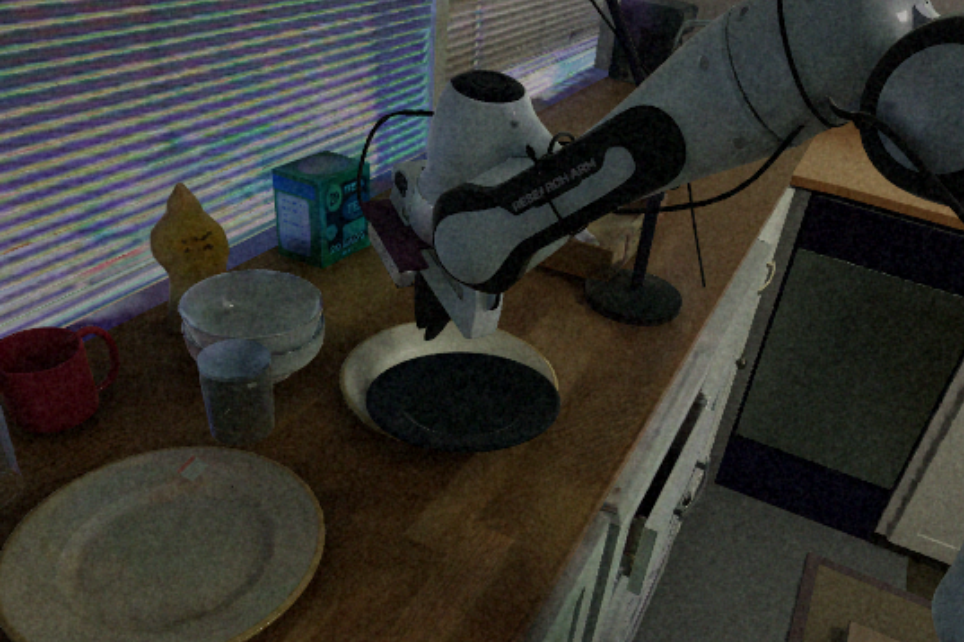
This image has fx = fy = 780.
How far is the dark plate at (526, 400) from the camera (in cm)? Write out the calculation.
Real span ≈ 21.7 cm
Edges: (366, 402), (559, 402)
Apparent span = 559 − 366 = 193 px
Distance = focal length × real span / apparent span = 780 × 21.7 / 193 = 87.7 cm
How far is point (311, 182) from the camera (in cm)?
108.1
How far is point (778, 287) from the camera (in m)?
1.99
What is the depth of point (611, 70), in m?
2.28
